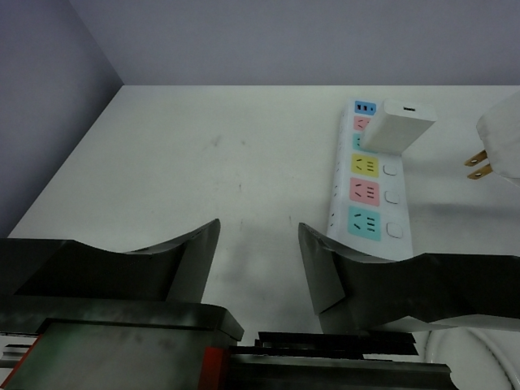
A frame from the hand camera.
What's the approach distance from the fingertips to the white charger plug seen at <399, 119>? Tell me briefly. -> The white charger plug seen at <399, 119> is 0.108 meters ahead.
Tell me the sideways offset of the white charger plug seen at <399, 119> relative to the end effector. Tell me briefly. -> About 0.155 meters right.
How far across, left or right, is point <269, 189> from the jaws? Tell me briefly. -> My estimate is 0.012 meters right.
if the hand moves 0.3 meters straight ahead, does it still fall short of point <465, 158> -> No.
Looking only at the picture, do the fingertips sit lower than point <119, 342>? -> No.
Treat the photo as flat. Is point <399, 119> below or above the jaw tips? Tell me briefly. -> Point <399, 119> appears above the jaw tips in the photo.
